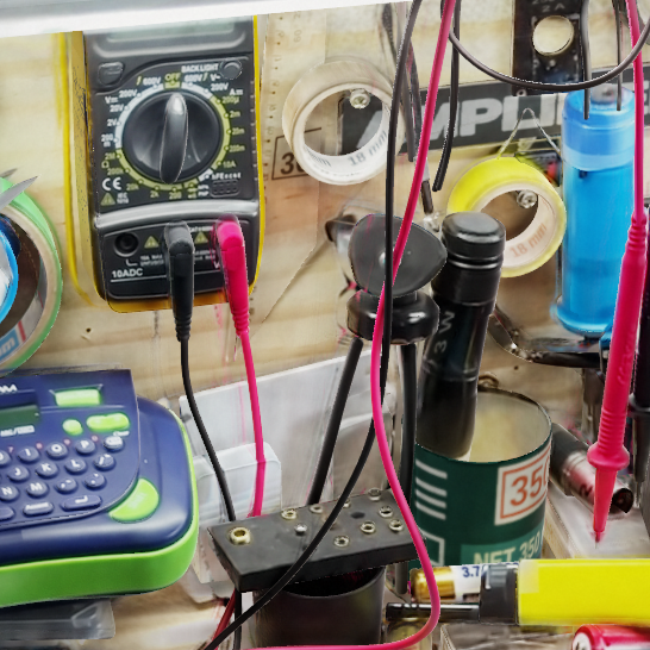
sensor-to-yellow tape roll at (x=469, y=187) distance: 864 mm
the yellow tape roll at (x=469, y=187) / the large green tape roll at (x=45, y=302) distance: 172 mm
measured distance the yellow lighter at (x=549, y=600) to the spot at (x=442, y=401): 93 mm
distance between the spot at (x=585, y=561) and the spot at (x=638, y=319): 96 mm
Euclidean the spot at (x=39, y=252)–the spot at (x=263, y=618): 163 mm
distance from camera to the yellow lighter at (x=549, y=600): 828 mm
